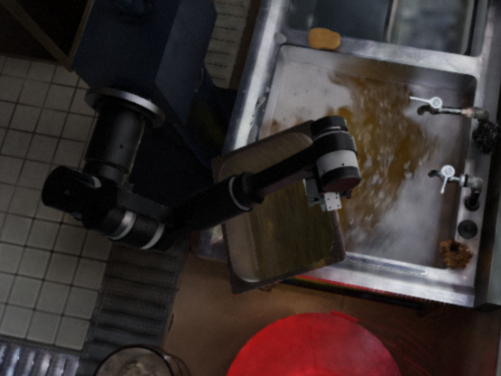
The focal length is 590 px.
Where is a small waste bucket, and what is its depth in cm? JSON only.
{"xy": [107, 374], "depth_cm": 190.6}
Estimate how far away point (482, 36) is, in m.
1.556
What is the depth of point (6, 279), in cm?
222.6
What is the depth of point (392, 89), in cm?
163.0
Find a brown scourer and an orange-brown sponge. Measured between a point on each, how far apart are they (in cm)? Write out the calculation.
Brown scourer: pixel (451, 253), depth ≈ 137.0 cm
Orange-brown sponge: pixel (318, 35), depth ≈ 153.3 cm
Gap across the image ≈ 63.2 cm
Depth gap = 153.3 − 137.0 = 16.3 cm
Straight-line distance = √(gap across the image² + depth gap²) = √(63.2² + 16.3²) = 65.3 cm
